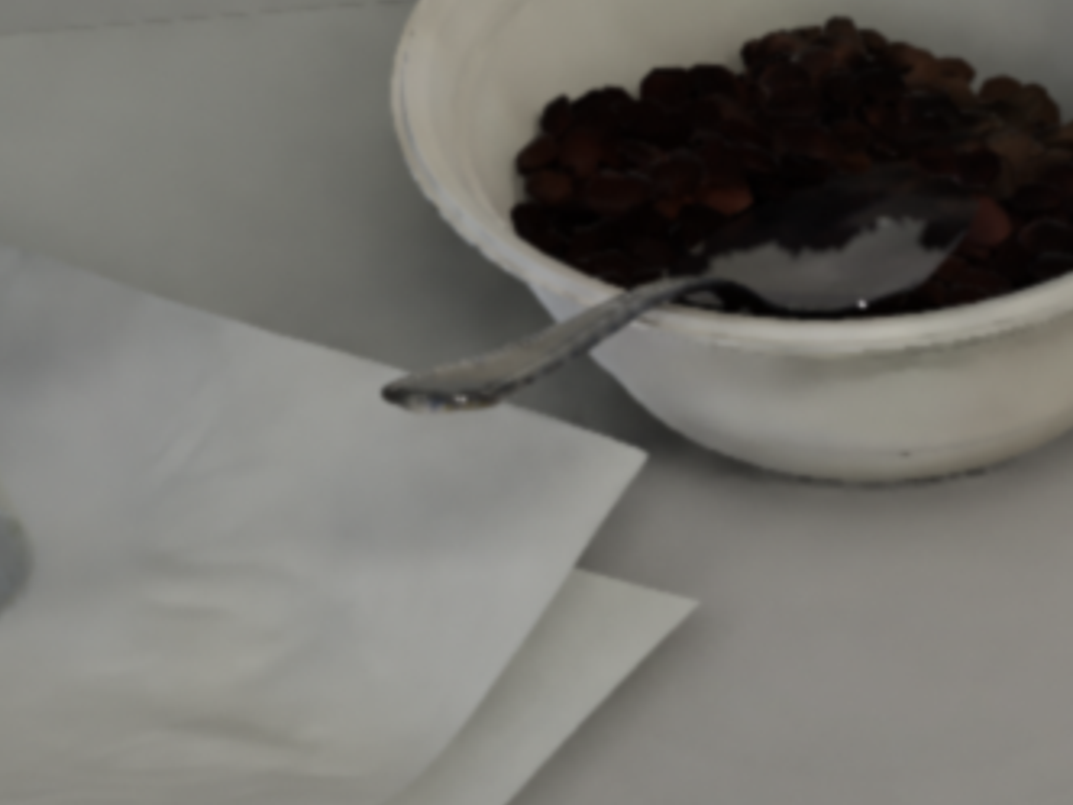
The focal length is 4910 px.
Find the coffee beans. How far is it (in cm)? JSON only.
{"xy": [563, 147], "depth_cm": 87.3}
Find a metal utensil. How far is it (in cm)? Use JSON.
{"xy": [883, 218], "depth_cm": 85.5}
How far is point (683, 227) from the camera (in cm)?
85.8
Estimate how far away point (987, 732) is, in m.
0.788
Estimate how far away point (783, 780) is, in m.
0.782
